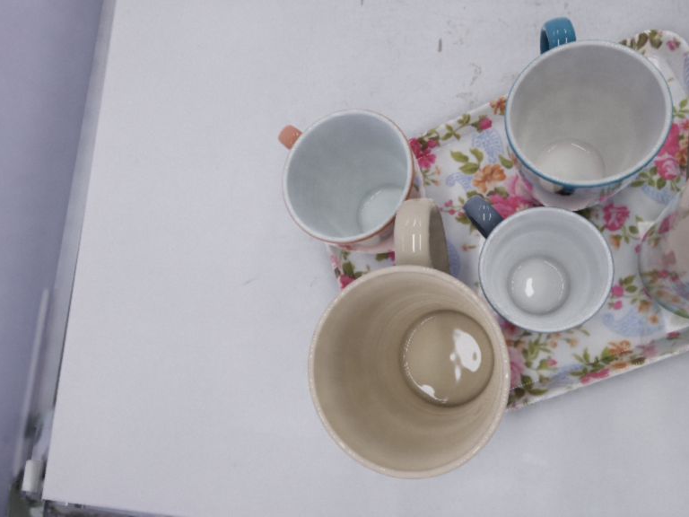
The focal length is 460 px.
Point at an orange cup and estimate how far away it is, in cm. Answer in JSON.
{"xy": [357, 179], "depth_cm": 34.4}
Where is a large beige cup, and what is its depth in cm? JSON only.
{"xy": [381, 372], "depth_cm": 29.6}
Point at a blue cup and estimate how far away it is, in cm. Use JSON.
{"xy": [576, 121], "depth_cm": 31.1}
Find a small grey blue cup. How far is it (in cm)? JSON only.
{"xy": [551, 281], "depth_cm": 32.1}
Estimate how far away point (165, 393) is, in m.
0.394
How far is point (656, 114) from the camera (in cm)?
24.3
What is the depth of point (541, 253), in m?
0.321
